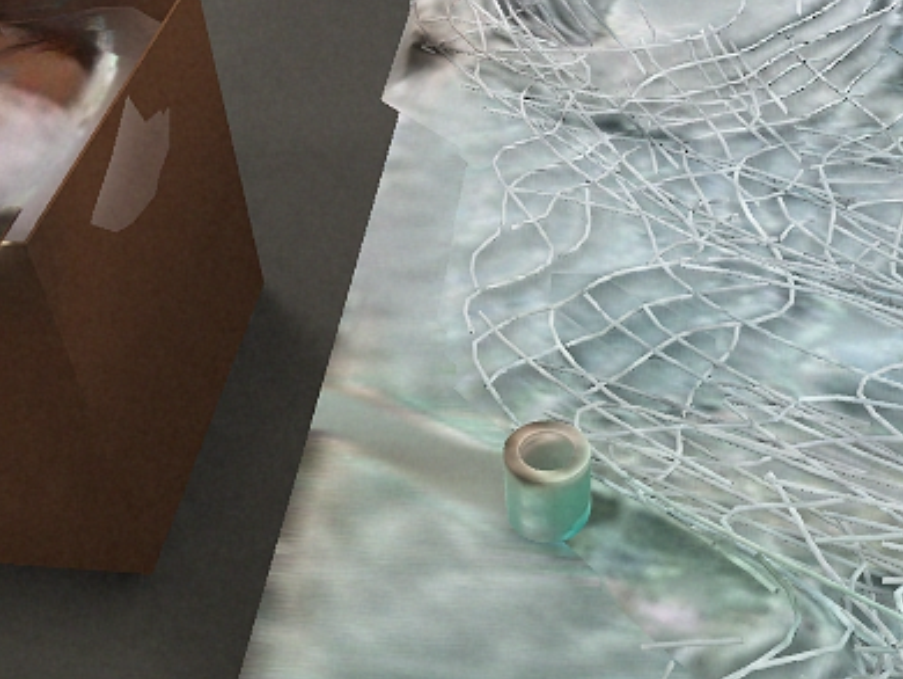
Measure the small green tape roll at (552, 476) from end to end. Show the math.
Real size ≈ 7.4 cm
Endpoints: (546, 420), (546, 541)
Size in pixels = 541 - 420 = 121 px
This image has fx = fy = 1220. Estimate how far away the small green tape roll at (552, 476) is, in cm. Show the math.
Depth = focal length × real size / size in pixels = 1220 × 7.4 / 121 = 74.6 cm
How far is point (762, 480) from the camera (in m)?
0.733
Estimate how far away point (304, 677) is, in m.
0.694
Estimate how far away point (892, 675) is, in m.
0.639
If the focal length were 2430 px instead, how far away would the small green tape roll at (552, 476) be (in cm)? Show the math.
Depth = focal length × real size / size in pixels = 2430 × 7.4 / 121 = 148.6 cm
